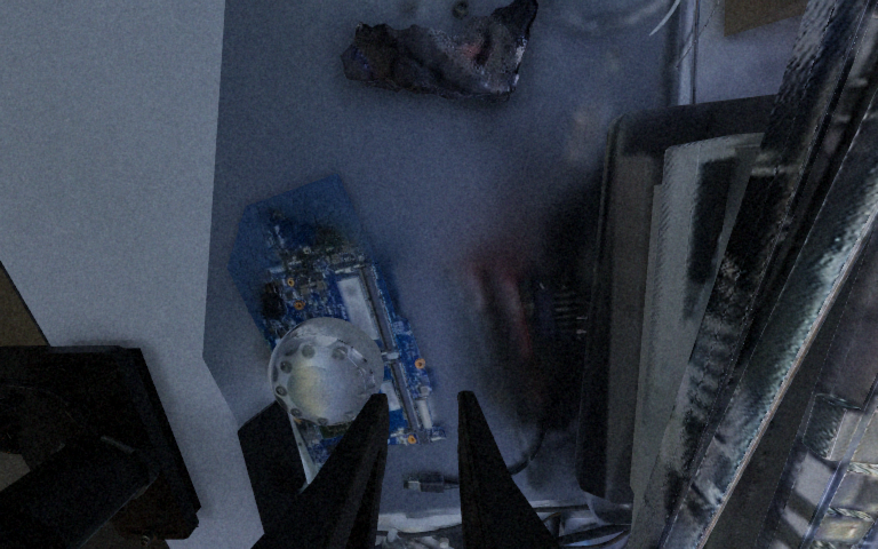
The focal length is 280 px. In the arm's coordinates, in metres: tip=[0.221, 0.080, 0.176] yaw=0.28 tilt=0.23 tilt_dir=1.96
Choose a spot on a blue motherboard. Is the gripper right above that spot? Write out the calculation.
Blue motherboard: at (328, 260)
Spot straight below the gripper: (435, 287)
Gap right in the picture ≈ -0.075 m
Gap up in the picture ≈ 0.021 m
Picture right, in the arm's axes = (cos(yaw), sin(yaw)) = (cos(0.28), sin(0.28)) = (0.961, 0.276)
Picture up, in the arm's axes = (-sin(yaw), cos(yaw)) = (-0.276, 0.961)
Move = gap right * picture right + gap up * picture up = -0.075 * (0.961, 0.276) + 0.021 * (-0.276, 0.961) = (-0.078, -0.001) m
Goal = tip + move = (0.221, 0.080) + (-0.078, -0.001) = (0.143, 0.079) m
Length of the move = sqrt((-0.078)^2 + (-0.001)^2) = 0.078 m
Lined up (within 0.02 m)? 0.078 >= 0.02, so no
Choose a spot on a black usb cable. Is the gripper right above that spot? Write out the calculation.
Black usb cable: at (422, 480)
Spot straight below the gripper: (435, 287)
Gap right in the picture ≈ -0.011 m
Gap up in the picture ≈ -0.181 m
Picture right, in the arm's axes = (cos(yaw), sin(yaw)) = (cos(0.28), sin(0.28)) = (0.961, 0.276)
Picture up, in the arm's axes = (-sin(yaw), cos(yaw)) = (-0.276, 0.961)
Move = gap right * picture right + gap up * picture up = -0.011 * (0.961, 0.276) + (-0.181) * (-0.276, 0.961) = (0.039, -0.177) m
Goal = tip + move = (0.221, 0.080) + (0.039, -0.177) = (0.260, -0.097) m
Length of the move = sqrt(0.039^2 + (-0.177)^2) = 0.181 m
Lined up (within 0.02 m)? 0.181 >= 0.02, so no
